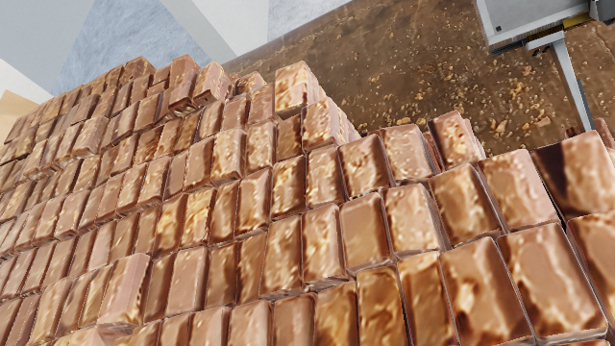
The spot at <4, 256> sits 46.8 centimeters from the camera.
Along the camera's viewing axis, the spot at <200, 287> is 31.4 centimeters out.
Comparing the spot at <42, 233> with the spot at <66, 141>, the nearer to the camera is the spot at <42, 233>.
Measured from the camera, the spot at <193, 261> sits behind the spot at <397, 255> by 7.8 centimeters.
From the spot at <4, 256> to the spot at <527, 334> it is 51.4 centimeters.
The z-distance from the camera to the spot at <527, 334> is 19.2 centimeters.
